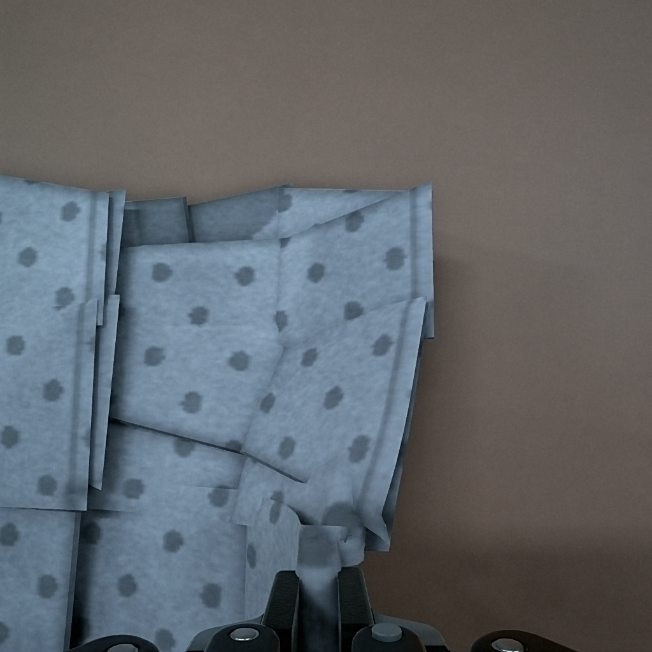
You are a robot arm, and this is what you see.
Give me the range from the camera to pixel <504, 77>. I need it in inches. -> Approximately 10 in.
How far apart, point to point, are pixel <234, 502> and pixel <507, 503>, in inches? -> Approximately 4 in.
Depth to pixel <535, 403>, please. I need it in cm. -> Approximately 23 cm.
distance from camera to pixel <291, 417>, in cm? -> Approximately 20 cm.
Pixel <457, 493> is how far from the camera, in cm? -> Approximately 22 cm.
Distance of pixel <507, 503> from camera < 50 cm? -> Yep.
